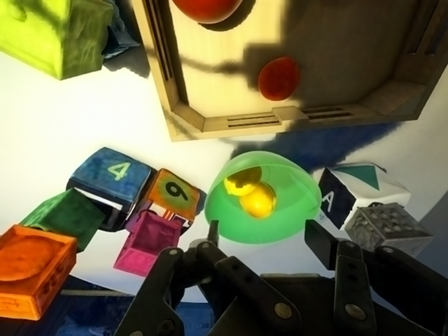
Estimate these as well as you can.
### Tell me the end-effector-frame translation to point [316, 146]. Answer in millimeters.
110mm right, then 69mm up, then 123mm forward

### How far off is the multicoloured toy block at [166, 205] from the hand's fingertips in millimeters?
approximately 137mm

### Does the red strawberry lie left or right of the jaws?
right

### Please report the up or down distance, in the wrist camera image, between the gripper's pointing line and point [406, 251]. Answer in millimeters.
55mm down

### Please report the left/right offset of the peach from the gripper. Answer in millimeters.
26mm right

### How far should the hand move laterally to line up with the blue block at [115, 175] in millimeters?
179mm left

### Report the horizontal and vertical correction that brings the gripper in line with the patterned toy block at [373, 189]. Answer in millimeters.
171mm right, then 12mm up

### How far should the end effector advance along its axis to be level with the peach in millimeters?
approximately 96mm

